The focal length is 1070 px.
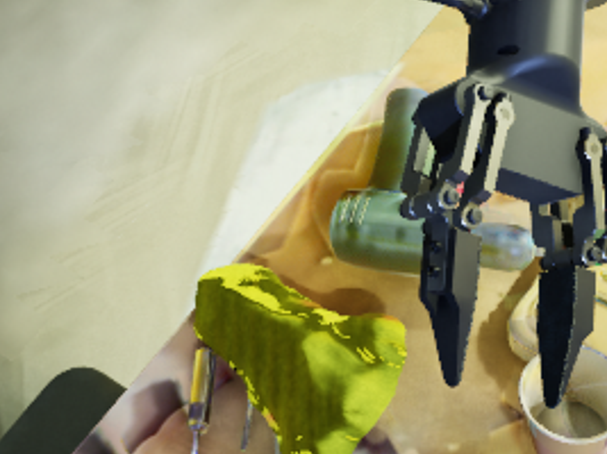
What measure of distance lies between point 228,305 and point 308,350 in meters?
0.091

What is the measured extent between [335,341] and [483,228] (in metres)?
0.154

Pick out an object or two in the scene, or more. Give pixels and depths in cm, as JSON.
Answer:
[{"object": "yellow screwdriver", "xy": [201, 414], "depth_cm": 86.0}, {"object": "yellow cloth", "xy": [301, 364], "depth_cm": 82.8}]

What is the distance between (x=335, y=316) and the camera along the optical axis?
0.848 m

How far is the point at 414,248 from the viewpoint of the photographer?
86.1cm

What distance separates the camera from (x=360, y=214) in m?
0.881

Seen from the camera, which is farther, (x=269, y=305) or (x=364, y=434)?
(x=269, y=305)

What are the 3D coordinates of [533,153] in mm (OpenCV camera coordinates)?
(95, -31, 450)

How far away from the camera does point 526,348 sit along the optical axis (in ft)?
2.731

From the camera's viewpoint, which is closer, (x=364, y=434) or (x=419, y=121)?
(x=419, y=121)

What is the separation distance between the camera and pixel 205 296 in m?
0.892

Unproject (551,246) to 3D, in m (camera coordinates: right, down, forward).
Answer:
(0.109, 0.009, 0.475)

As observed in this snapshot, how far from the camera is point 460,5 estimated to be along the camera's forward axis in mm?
448

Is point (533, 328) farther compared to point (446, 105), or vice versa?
point (533, 328)

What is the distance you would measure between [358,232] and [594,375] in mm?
217

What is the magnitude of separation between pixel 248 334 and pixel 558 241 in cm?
42.4

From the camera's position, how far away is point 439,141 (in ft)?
1.471

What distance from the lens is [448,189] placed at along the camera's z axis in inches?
16.57
